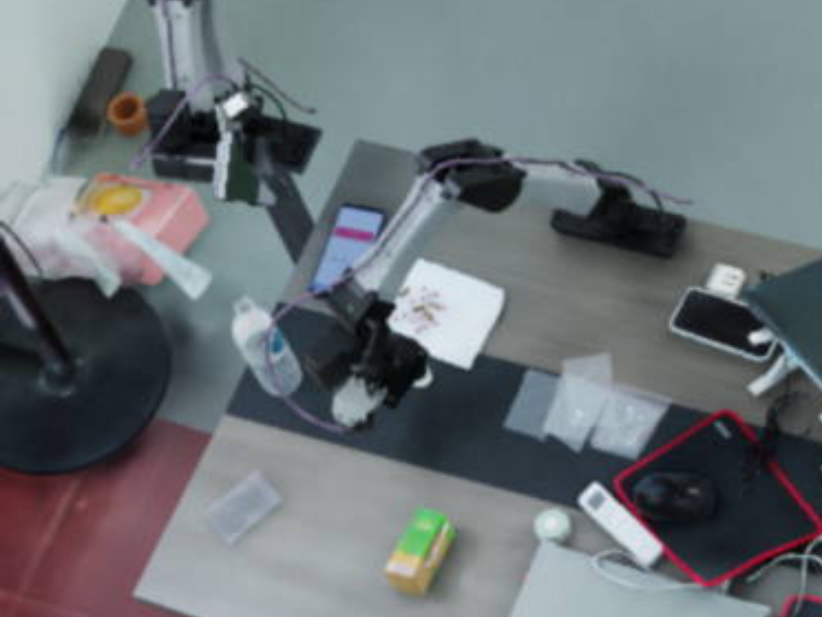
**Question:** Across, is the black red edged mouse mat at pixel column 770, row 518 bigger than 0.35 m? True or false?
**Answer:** False.

